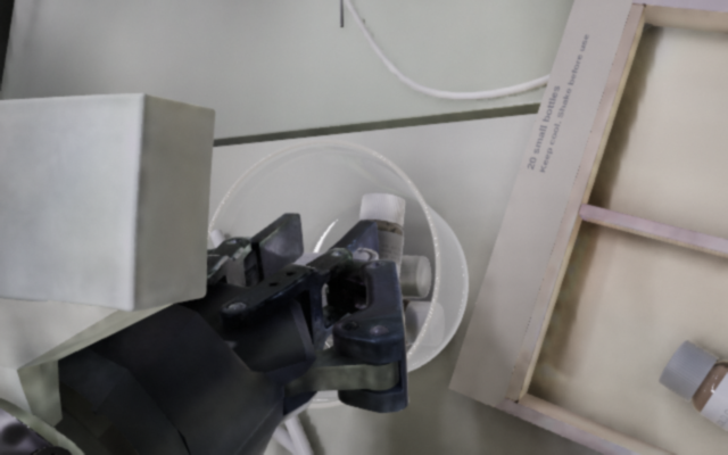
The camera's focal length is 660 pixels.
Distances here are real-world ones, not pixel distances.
**Question:** Distance, the spot at (250, 150) to the spot at (523, 99)? Round it.
**Answer:** I get 17 centimetres.

**Question:** What's the range from the camera to the small bottle near (706, 381)? Round it.
**Answer:** That's 26 centimetres.

**Question:** Let me know the depth of the spot at (584, 380). Round it.
**Answer:** Looks like 30 centimetres.

